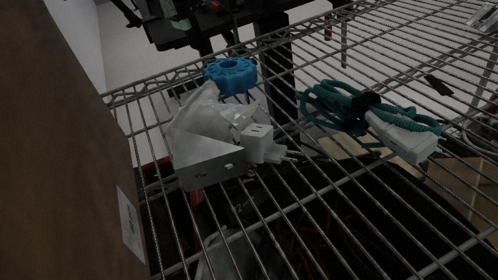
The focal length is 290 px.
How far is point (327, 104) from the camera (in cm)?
32.9
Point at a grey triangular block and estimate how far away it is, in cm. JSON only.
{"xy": [189, 159], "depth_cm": 29.6}
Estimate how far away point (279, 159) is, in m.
0.302
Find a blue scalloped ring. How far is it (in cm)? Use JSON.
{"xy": [231, 69], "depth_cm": 42.3}
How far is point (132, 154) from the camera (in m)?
1.499
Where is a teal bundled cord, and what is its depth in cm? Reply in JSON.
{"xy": [390, 120], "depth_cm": 26.9}
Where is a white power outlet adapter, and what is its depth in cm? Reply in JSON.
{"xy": [253, 142], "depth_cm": 30.2}
